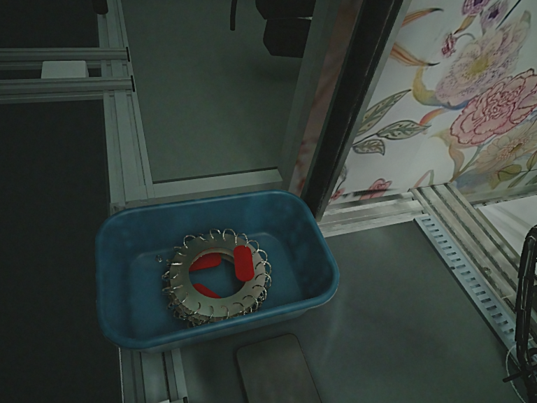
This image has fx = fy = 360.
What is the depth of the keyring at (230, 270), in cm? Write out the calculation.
Real span ~ 11.7 cm
Edges: (170, 285), (267, 261)
Span in the image = sqrt((267 - 170)**2 + (285 - 261)**2) = 100 px
Distance from the camera = focal length * real span / span in the image = 360 * 11.7 / 100 = 42.1 cm
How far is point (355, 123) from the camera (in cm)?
41.0
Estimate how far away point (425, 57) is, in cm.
42.0
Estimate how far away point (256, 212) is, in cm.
47.6
